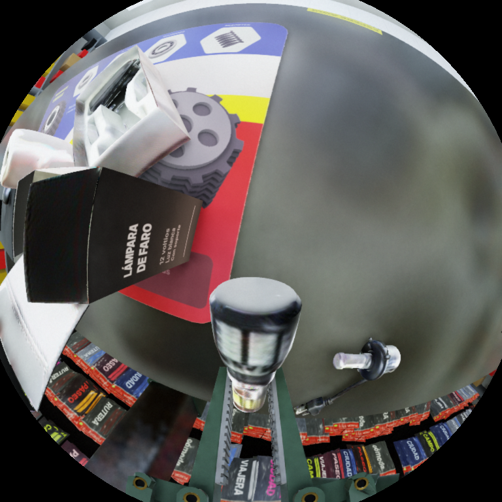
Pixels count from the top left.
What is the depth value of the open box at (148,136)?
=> 113 millimeters
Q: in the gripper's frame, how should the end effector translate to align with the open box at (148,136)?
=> 81 millimeters left; 158 millimeters up
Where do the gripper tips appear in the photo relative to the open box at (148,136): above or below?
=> below
